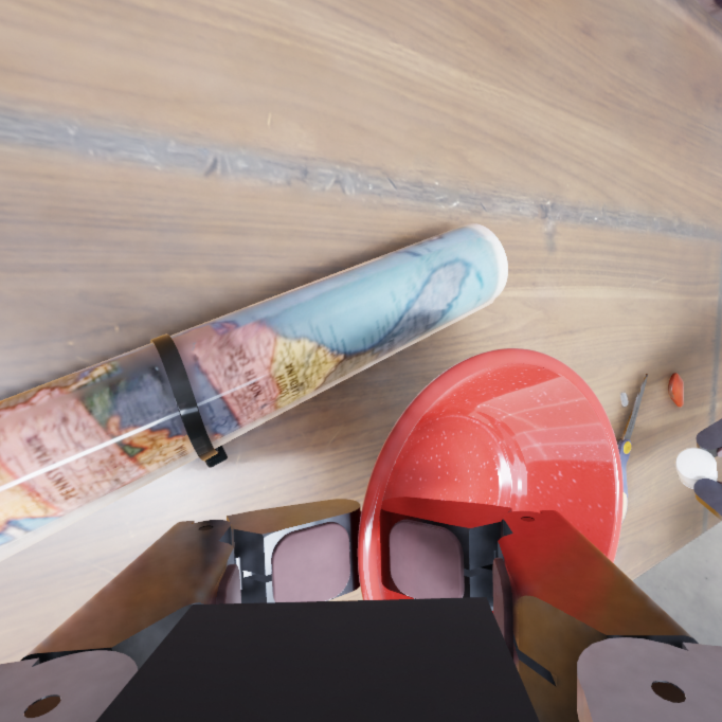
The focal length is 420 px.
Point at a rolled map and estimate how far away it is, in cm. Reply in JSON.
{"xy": [212, 390], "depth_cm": 20.1}
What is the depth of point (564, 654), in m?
0.095
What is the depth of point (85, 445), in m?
0.177
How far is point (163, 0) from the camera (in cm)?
22.6
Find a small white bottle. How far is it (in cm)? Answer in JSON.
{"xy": [689, 465], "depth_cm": 41.4}
